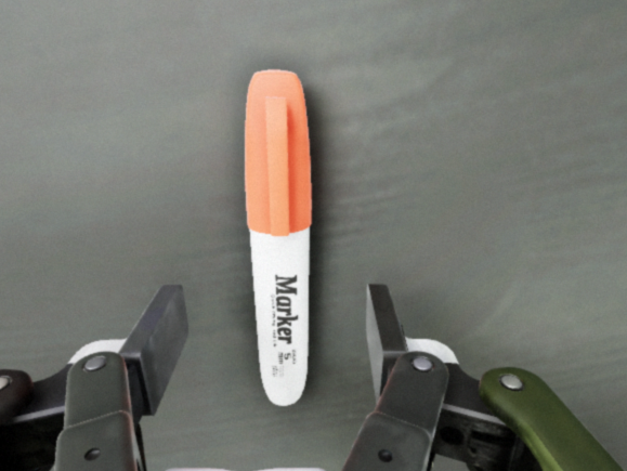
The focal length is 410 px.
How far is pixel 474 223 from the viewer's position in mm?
161

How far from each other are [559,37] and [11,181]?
0.644ft

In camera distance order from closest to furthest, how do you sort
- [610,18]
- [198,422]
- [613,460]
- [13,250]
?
1. [613,460]
2. [610,18]
3. [13,250]
4. [198,422]

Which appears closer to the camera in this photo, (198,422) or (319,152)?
(319,152)

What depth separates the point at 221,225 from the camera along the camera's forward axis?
0.526 ft

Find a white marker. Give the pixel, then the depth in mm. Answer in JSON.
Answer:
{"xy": [273, 297], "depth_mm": 154}

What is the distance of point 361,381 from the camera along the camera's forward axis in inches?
7.60

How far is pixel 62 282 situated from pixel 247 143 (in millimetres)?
103

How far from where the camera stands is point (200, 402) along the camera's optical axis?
198 millimetres

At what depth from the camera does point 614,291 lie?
174 millimetres

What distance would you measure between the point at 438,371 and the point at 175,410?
0.501 ft

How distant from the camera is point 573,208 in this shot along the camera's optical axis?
0.519 ft

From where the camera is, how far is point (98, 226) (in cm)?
16.0

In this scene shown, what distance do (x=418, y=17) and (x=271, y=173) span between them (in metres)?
0.068

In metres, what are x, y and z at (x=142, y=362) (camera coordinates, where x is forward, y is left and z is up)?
(0.105, 0.043, -0.032)

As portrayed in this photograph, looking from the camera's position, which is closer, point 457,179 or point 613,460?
point 613,460

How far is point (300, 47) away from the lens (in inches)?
5.31

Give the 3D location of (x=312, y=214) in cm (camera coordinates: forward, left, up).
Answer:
(15.9, 0.0, 0.8)
